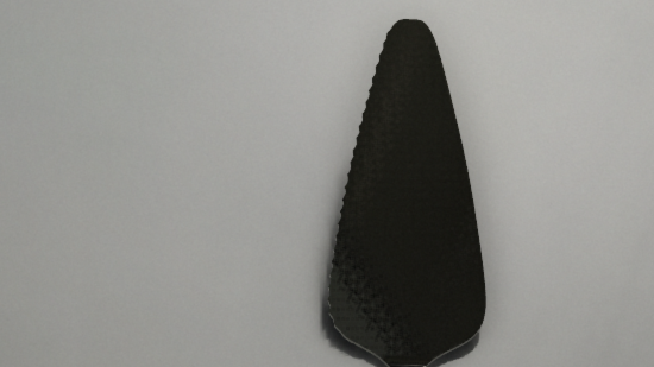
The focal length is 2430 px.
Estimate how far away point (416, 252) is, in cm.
73.1
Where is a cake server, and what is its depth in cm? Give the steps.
Location: (403, 316)
Edge pixels: (340, 212), (475, 212)
Apparent span = 475 − 340 = 135 px
True span ≈ 4.1 cm
Depth = focal length × true span ÷ apparent span = 2430 × 4.1 ÷ 135 = 73.8 cm
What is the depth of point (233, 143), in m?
0.758
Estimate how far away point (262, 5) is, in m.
0.788
